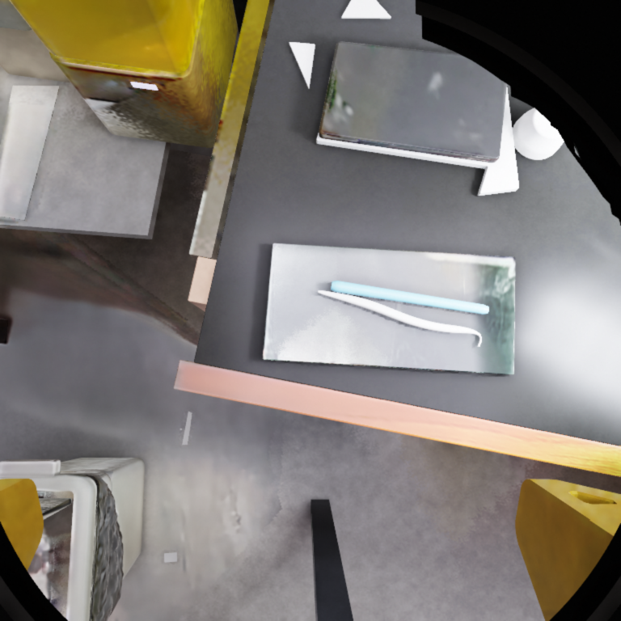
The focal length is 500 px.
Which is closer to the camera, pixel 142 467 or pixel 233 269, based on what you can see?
pixel 233 269

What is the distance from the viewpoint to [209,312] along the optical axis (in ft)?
1.303

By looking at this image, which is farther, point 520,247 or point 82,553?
point 82,553

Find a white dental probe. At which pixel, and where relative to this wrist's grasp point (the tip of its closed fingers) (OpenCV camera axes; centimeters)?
[393, 314], offset (7.1, -3.5, 28.8)

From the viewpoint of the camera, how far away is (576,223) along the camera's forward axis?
1.349 feet

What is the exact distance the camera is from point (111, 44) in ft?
1.474

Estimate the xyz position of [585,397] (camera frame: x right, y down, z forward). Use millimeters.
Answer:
(217, 69, 393)

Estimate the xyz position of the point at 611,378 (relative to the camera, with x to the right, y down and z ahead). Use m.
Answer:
(0.239, 0.054, 0.395)

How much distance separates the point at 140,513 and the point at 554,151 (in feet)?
3.565

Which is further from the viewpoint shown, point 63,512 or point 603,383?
point 63,512

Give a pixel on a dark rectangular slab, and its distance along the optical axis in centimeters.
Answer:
[380,86], 40.7 centimeters

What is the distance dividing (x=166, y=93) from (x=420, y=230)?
0.307 meters

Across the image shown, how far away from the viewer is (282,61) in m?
0.426

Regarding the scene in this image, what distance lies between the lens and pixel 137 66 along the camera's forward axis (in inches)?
18.82

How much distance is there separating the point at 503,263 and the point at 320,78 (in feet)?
0.716

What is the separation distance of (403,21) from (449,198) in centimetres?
16.4

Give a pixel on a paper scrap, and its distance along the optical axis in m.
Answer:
(298, 51), 0.425 m

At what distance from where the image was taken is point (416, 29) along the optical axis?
43.2 centimetres

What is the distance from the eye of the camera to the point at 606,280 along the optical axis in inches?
15.96

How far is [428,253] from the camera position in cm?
39.9

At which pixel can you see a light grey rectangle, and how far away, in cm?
(22, 118), 63.3 cm

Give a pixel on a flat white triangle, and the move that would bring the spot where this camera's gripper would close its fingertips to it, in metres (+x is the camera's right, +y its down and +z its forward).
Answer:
[369,6], offset (0.058, -0.302, 0.333)
